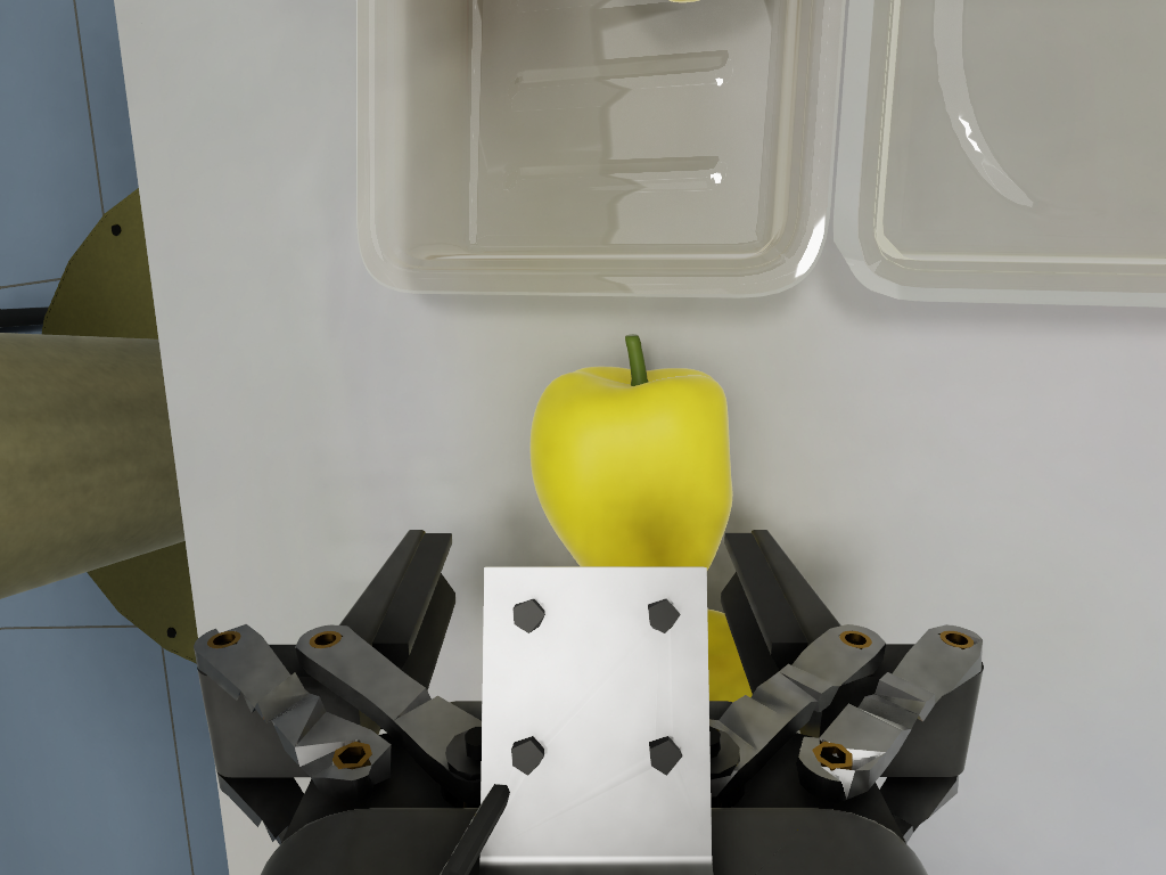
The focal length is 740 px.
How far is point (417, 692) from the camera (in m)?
0.13
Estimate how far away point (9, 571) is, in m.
0.39
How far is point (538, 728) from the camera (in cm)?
8.8
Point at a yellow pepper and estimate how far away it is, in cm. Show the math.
Location: (614, 441)
Edge pixels: (530, 447), (729, 453)
Apparent span = sqrt((729 - 530)^2 + (453 - 447)^2) = 199 px
Physical span: about 6.6 cm
Depth = focal length * physical span / apparent span = 740 * 6.6 / 199 = 24.5 cm
